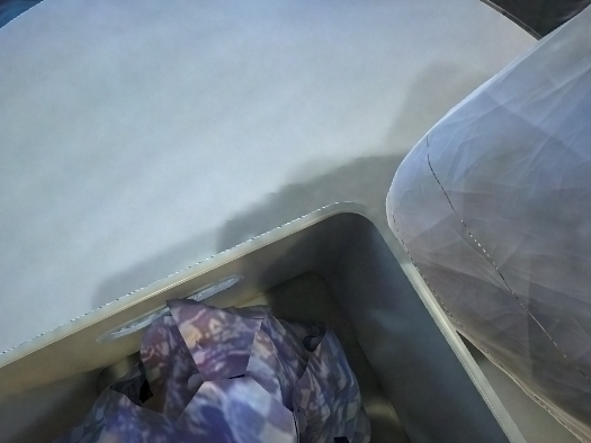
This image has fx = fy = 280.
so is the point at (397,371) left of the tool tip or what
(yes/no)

no

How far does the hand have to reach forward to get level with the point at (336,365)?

about 0.028 m

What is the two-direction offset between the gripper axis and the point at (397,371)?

0.112 m right / 0.023 m up

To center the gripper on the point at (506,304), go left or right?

right

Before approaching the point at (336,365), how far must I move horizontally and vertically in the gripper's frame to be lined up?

0.055 m right / 0.036 m up

